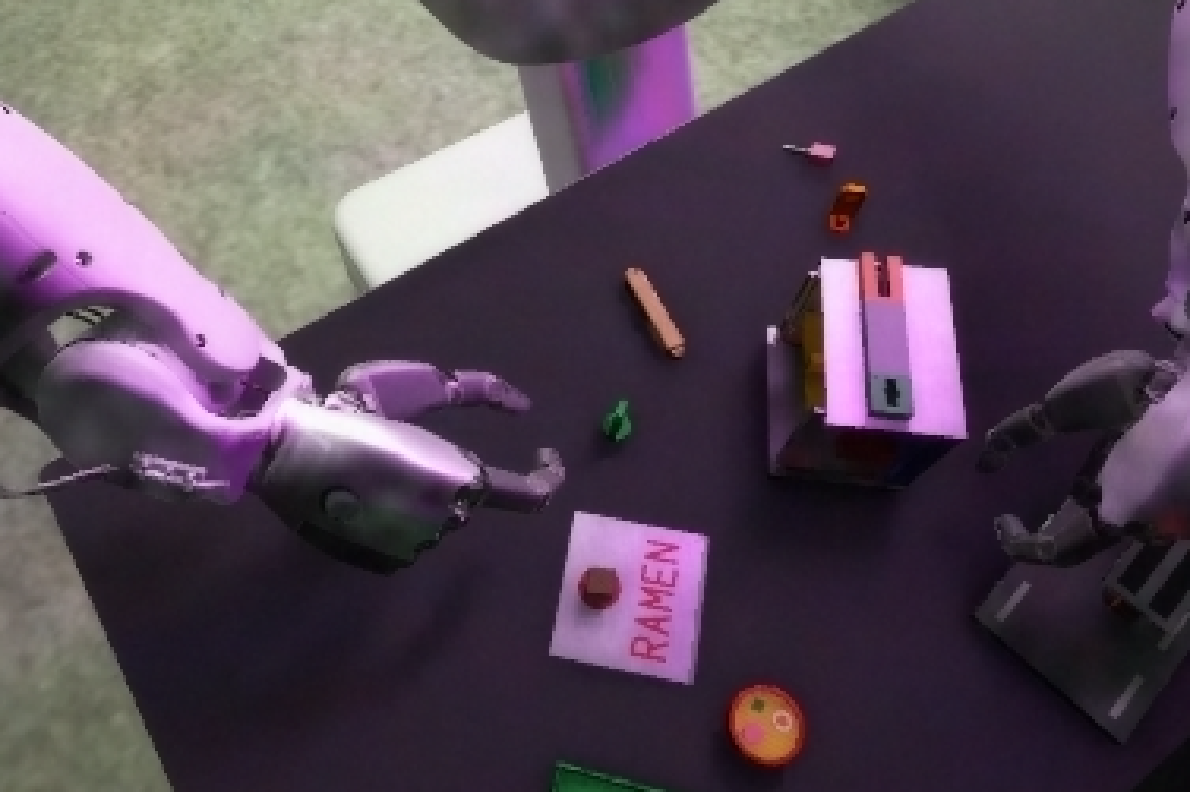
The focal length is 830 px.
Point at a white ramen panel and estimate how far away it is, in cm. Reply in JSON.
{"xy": [651, 632], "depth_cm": 56.4}
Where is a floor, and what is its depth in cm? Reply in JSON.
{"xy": [793, 383], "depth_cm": 63.7}
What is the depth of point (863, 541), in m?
0.596
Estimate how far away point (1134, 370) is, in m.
0.458
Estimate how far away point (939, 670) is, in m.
0.557
